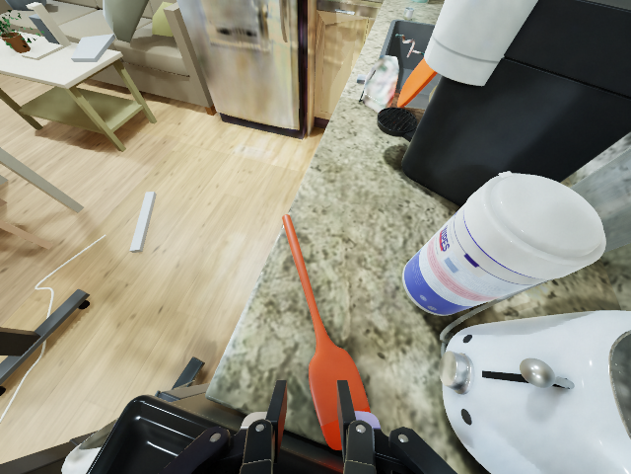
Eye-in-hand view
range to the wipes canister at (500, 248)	0.20 metres.
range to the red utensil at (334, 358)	0.31 metres.
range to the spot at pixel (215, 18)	1.30 metres.
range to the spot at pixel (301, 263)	0.37 metres.
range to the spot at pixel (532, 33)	0.26 metres.
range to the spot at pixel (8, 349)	0.89 metres.
